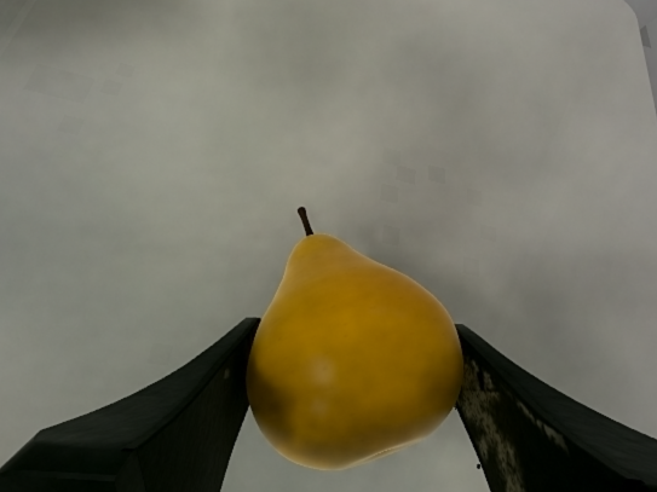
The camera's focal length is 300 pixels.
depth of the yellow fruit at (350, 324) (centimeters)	8.0
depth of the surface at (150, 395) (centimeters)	6.8
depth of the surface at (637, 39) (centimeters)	35.0
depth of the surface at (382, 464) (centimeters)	18.6
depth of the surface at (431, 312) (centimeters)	8.9
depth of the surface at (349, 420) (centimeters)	7.5
